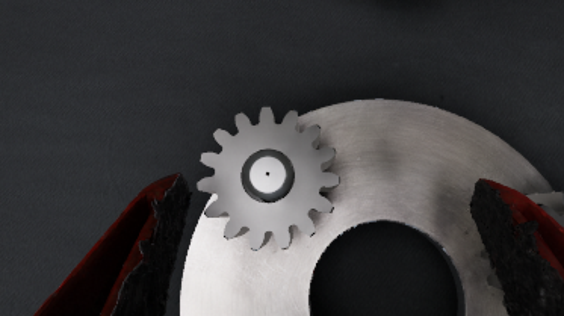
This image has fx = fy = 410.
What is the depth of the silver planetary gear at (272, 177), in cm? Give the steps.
Actual size: about 4.0 cm
Opposite edges: (198, 181), (335, 174)
Size in the image = sqrt((335 - 198)^2 + (181 - 174)^2) = 137 px
Distance from the camera = focal length * actual size / size in the image = 410 * 4.0 / 137 = 12.0 cm
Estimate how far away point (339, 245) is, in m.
0.147
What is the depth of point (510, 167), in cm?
14.3
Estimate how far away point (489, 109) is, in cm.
15.6
